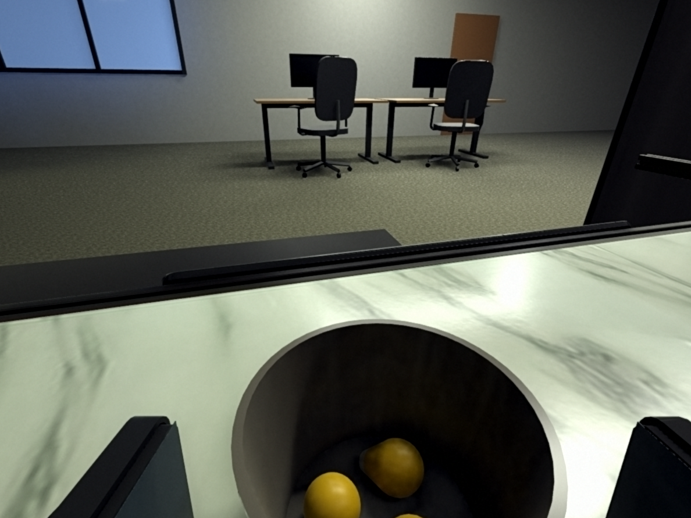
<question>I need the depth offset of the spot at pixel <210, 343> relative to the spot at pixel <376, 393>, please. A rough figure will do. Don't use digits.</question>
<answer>Five centimetres.</answer>
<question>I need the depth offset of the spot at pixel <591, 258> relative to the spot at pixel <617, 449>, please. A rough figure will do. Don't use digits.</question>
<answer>Thirteen centimetres.</answer>
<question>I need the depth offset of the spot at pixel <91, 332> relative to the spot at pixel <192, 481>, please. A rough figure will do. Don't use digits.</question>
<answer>Six centimetres.</answer>
